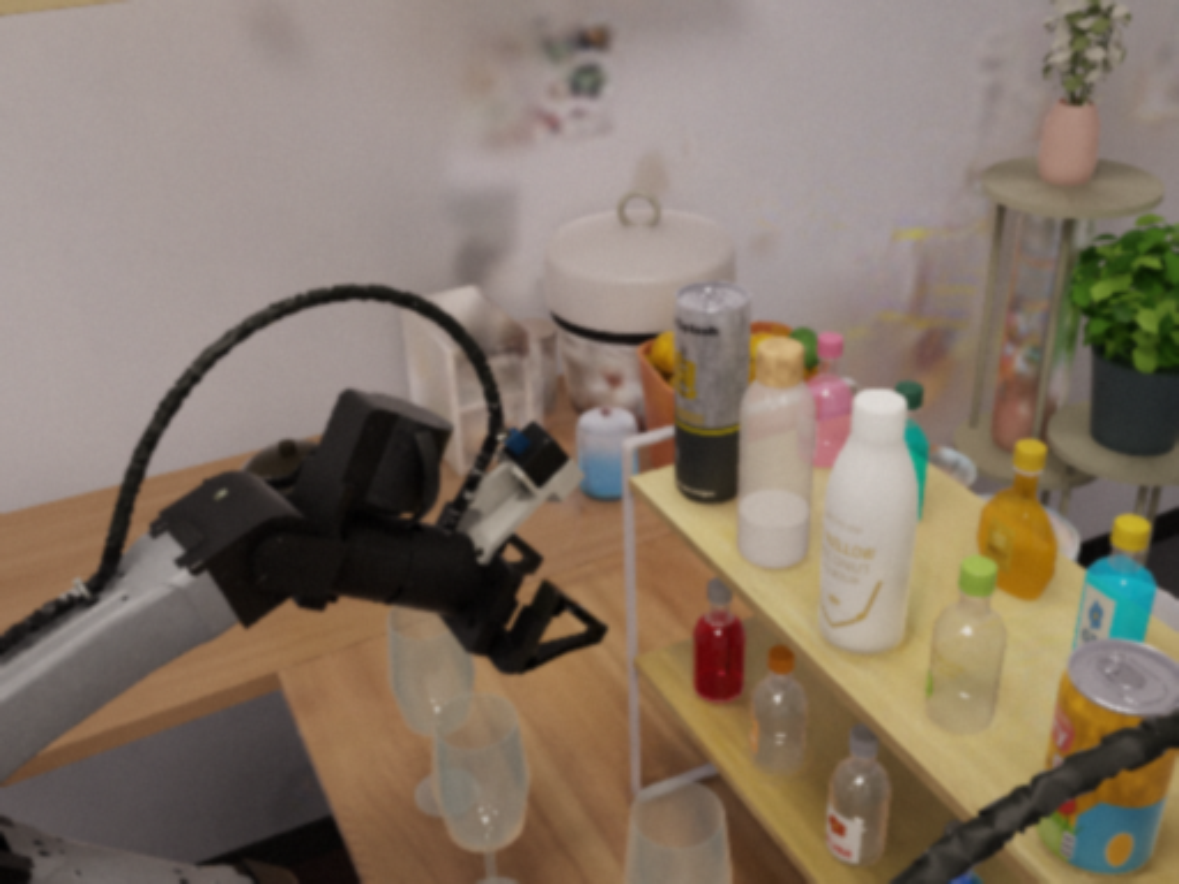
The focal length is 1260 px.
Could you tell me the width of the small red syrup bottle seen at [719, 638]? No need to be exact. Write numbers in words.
Four centimetres

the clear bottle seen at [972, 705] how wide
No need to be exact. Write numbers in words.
Four centimetres

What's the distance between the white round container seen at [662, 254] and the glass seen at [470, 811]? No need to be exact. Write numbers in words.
Eighty-five centimetres

